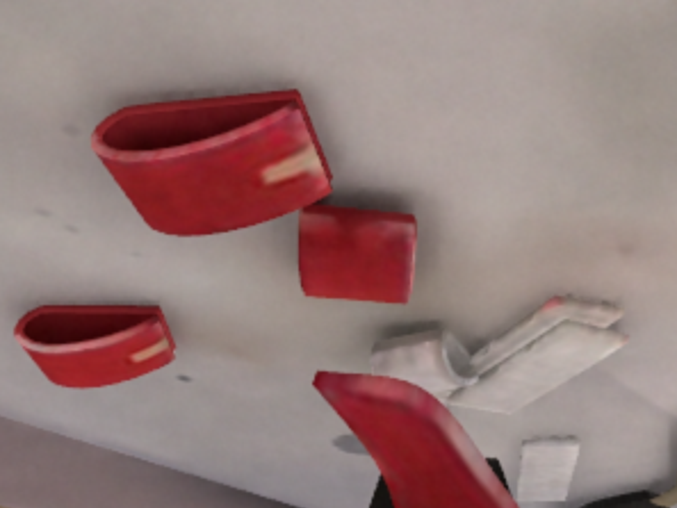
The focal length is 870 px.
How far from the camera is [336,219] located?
0.128 m

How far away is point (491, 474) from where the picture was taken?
9.1 centimetres

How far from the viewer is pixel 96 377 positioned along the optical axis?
16.8 cm

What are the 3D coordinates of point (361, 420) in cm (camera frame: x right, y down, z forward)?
(0.3, 1.8, 9.3)

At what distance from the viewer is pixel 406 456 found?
0.308ft

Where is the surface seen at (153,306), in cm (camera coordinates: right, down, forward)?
(-3.3, 1.0, 16.2)

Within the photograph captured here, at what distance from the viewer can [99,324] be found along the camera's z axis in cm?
16.7

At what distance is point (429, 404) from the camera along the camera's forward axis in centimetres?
8.8

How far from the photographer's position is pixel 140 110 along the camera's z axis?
0.117 metres

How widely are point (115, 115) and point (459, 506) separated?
0.215ft

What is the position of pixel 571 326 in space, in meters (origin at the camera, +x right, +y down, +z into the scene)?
(0.042, 0.013, 0.154)

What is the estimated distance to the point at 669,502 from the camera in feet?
0.769

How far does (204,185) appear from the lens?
116 millimetres
